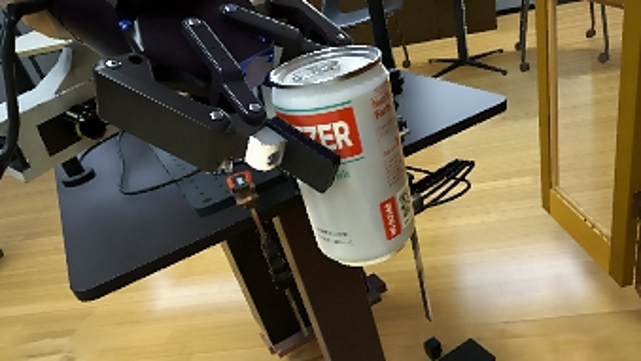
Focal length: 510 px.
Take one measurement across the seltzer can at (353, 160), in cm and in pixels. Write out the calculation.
Real span ≈ 11.4 cm
Edge pixels: (318, 51), (385, 260)
Span in pixels = sqrt((385 - 318)^2 + (260 - 51)^2) = 219 px
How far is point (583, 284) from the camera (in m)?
1.451
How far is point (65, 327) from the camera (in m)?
1.770
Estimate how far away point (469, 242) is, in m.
1.724
